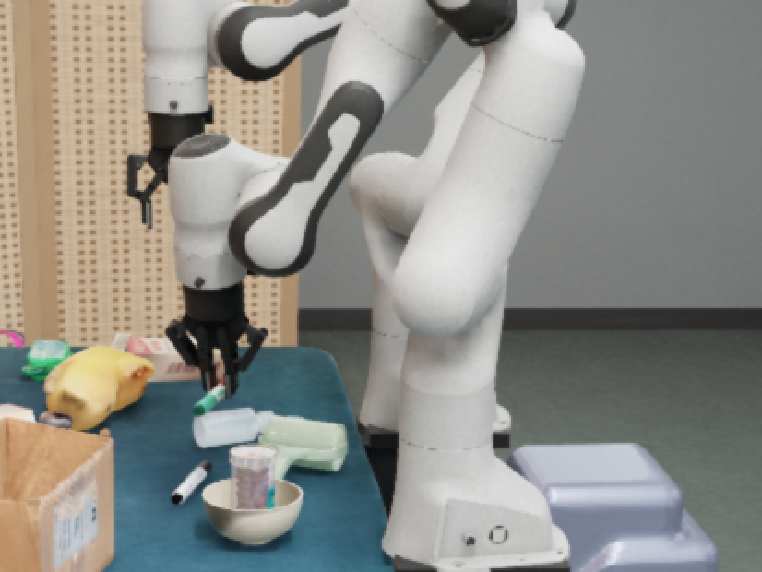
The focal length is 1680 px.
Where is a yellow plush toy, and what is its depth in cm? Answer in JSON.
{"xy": [85, 405], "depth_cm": 236.1}
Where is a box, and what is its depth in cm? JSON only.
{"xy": [35, 556], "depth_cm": 173.5}
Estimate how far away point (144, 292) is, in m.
3.26
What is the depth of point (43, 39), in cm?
305.7
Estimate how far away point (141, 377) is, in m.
2.45
